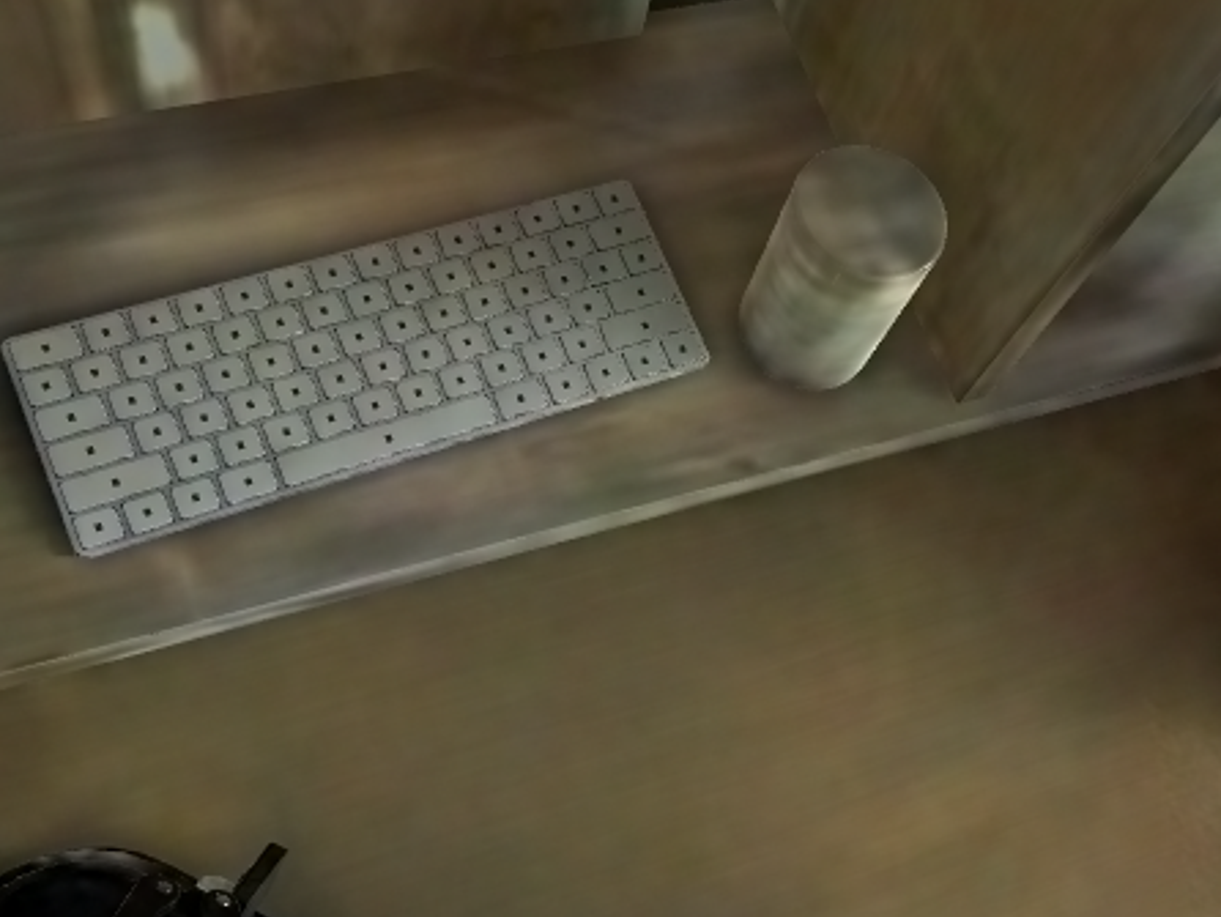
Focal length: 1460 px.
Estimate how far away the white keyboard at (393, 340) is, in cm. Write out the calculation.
Physical span ≈ 27.6 cm
Edge pixels: (38, 451), (665, 256)
Span in pixels = sqrt((665 - 38)^2 + (451 - 256)^2) = 657 px
Distance from the camera = focal length * physical span / span in pixels = 1460 * 27.6 / 657 = 61.3 cm
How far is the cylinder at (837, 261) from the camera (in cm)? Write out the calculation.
Physical span ≈ 11.0 cm
Edge pixels: (764, 372), (905, 159)
Span in pixels = sqrt((905 - 764)^2 + (372 - 159)^2) = 255 px
Distance from the camera = focal length * physical span / span in pixels = 1460 * 11.0 / 255 = 63.0 cm
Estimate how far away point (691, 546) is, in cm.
64.5
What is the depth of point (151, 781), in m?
0.563
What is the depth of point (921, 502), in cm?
67.7
